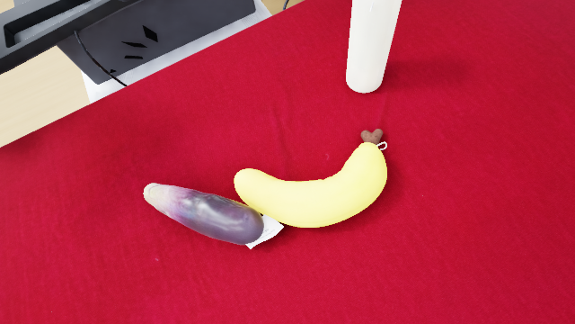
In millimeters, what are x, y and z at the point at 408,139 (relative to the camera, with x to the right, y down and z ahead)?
(150, -29, 393)

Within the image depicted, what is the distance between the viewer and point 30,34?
0.518 metres

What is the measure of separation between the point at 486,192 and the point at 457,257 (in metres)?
0.084

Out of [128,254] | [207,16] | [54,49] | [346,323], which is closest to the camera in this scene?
[346,323]

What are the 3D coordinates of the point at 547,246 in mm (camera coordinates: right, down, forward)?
(268, 86, 325)

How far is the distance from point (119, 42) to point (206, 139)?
0.402 m

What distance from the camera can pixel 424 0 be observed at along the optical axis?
0.488 m

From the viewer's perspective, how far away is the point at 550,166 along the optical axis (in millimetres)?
359

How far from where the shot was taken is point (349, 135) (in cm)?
40.4

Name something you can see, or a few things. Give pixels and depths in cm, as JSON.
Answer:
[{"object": "eggplant", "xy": [217, 217], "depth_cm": 32.6}, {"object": "yellow plush banana", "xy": [265, 192], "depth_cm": 33.5}, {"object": "white candle", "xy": [370, 40], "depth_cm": 34.3}]

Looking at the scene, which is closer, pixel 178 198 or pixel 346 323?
pixel 346 323

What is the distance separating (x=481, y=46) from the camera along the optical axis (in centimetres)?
44.0

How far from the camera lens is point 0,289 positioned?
0.369 meters

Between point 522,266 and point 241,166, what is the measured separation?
1.062 ft

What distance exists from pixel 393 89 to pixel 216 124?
0.804ft

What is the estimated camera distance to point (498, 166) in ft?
1.200

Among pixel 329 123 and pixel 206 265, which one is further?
pixel 329 123

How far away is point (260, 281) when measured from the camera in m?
0.341
